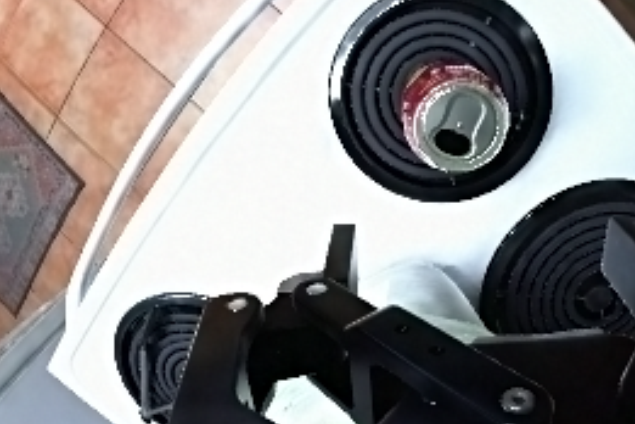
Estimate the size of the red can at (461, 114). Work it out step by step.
True size ≈ 6.4 cm
Endpoints: (401, 114), (507, 114)
Size in the image = 507 − 401 = 106 px
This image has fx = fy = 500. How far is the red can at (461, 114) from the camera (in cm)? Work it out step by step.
Distance = focal length × true size ÷ size in the image = 500 × 6.4 ÷ 106 = 30.2 cm
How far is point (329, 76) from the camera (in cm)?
40.3
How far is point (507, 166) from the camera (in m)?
0.421
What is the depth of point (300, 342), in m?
0.112
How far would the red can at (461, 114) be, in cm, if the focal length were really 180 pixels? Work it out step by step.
Distance = focal length × true size ÷ size in the image = 180 × 6.4 ÷ 106 = 10.9 cm
